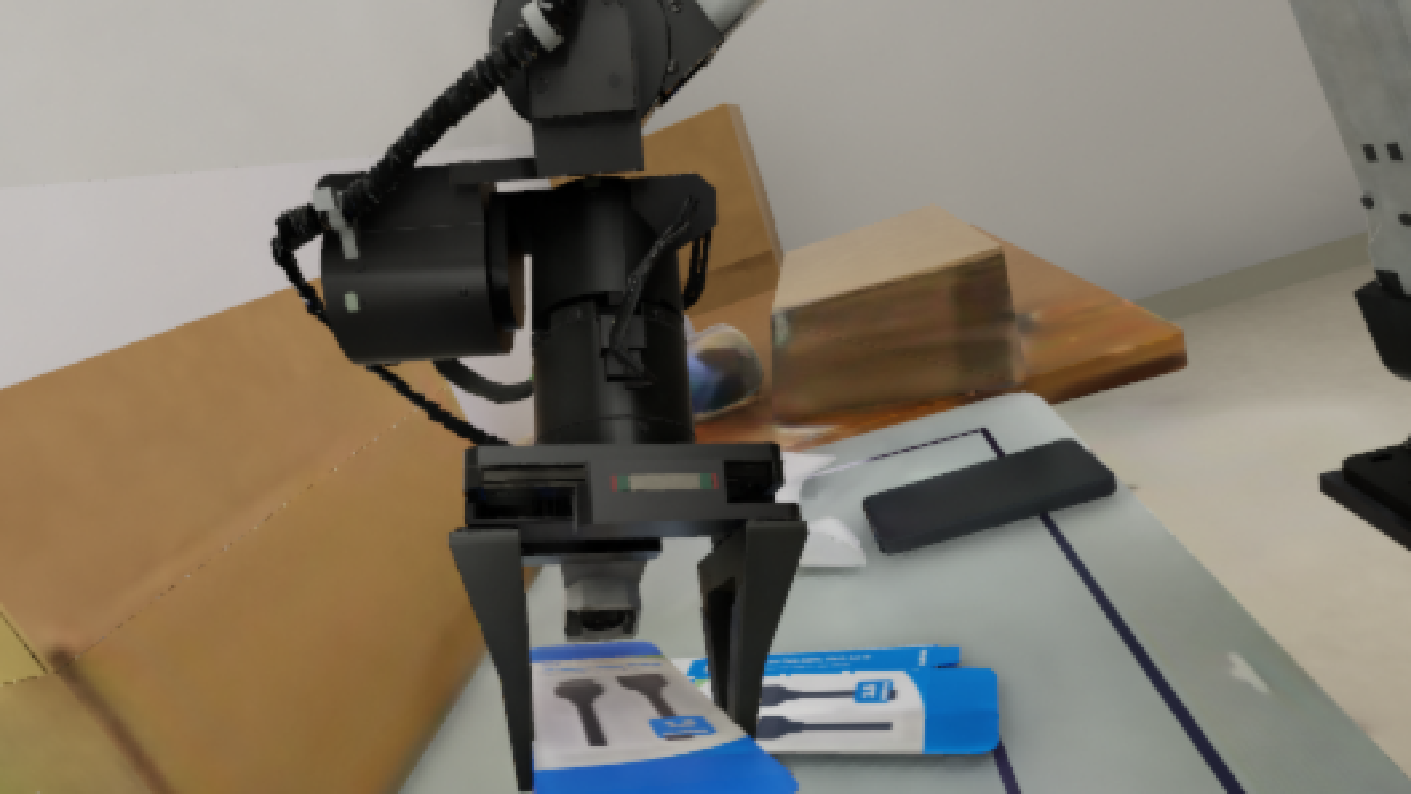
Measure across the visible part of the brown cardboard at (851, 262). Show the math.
Physical span ≈ 21.6 cm
Opposite edges: (778, 284), (971, 227)
Span in the image = √((971 - 778)² + (284 - 227)²) = 201 px
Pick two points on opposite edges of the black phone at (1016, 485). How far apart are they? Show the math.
Physical span ≈ 16.8 cm
Opposite edges: (869, 526), (1103, 462)
Span in the image = √((1103 - 869)² + (526 - 462)²) = 243 px
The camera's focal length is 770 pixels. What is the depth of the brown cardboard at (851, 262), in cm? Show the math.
Depth = focal length × physical span / span in the image = 770 × 21.6 / 201 = 82.7 cm
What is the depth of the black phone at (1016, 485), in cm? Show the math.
Depth = focal length × physical span / span in the image = 770 × 16.8 / 243 = 53.2 cm
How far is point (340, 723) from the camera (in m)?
0.491
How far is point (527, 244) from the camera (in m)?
0.314
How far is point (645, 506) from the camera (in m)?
0.232
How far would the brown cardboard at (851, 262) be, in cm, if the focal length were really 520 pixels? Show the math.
Depth = focal length × physical span / span in the image = 520 × 21.6 / 201 = 55.9 cm
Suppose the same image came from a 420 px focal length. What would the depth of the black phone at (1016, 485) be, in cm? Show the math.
Depth = focal length × physical span / span in the image = 420 × 16.8 / 243 = 29.0 cm
